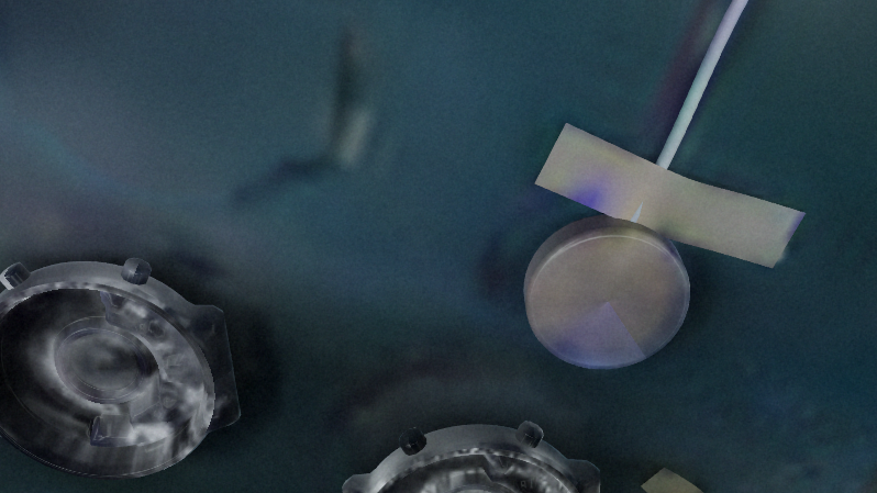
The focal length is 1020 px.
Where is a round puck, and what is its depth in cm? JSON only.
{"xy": [595, 289], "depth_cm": 18.2}
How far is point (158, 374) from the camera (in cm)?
19.4
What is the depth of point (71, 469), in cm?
19.6
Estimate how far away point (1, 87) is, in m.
0.171
